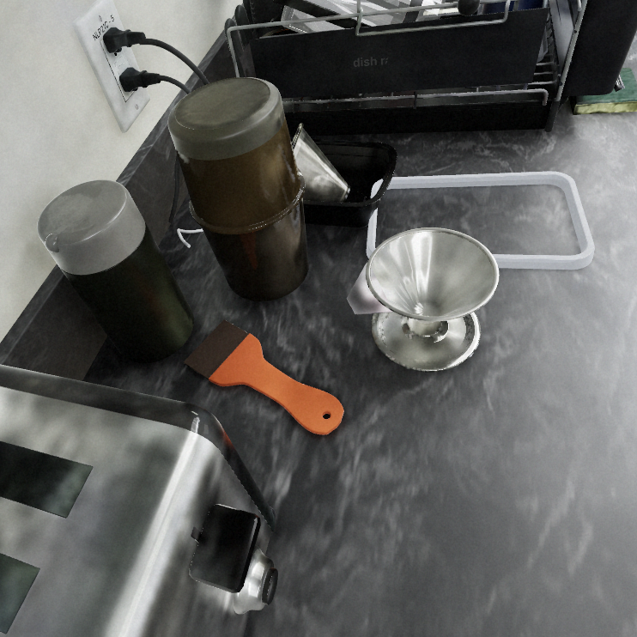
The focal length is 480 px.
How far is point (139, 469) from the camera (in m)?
0.230
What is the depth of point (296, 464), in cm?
40.8
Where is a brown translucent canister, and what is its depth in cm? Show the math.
Position in the image: (255, 267)
Edge pixels: (220, 268), (307, 244)
Size in the image = √((307 − 220)² + (268 − 244)²) = 90 px
Actual size ≈ 9.5 cm
Distance from the camera = focal length × actual size ÷ size in the image = 480 × 9.5 ÷ 90 = 50.7 cm
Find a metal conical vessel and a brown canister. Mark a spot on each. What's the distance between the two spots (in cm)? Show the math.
Metal conical vessel: at (417, 265), depth ≈ 44.3 cm
Brown canister: at (218, 131), depth ≈ 37.4 cm
Gap across the image ≈ 20.5 cm
Depth gap = 44.3 − 37.4 = 6.9 cm
Distance = √(gap across the image² + depth gap²) = √(20.5² + 6.9²) = 21.6 cm
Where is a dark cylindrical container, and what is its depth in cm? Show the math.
Position in the image: (150, 330)
Edge pixels: (97, 320), (175, 279)
Size in the image = √((175 − 97)² + (320 − 279)²) = 88 px
Actual size ≈ 8.6 cm
Distance from the camera = focal length × actual size ÷ size in the image = 480 × 8.6 ÷ 88 = 46.9 cm
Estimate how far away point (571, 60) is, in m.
0.529
